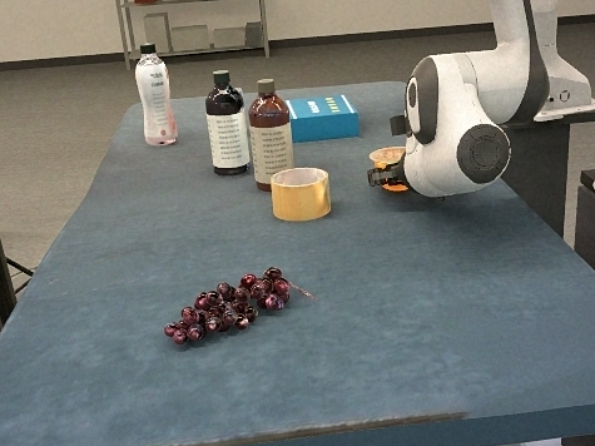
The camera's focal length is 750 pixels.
Question: How far does the camera sit from the yellow tape roll near <288, 194>, in mm? Number only.
Answer: 1111

Question: Pick the farther one: the blue box near <311, 115> or the spot at <465, 223>.
Answer: blue box near <311, 115>

Question: what depth is the spot at <310, 401> at
In mm, please. Number only.
Answer: 707

Question: which is nearer, the reddish brown bottle near <269, 125> or the spot at <165, 144>
Answer: reddish brown bottle near <269, 125>

Question: How far back from the lens is the pink drink bottle near <154, 77>, in mm? Number only.
Answer: 1506

Question: Quick one: the spot at <472, 271> or the dark brown bottle near <221, 120>, which is farther out from the camera?
Answer: dark brown bottle near <221, 120>

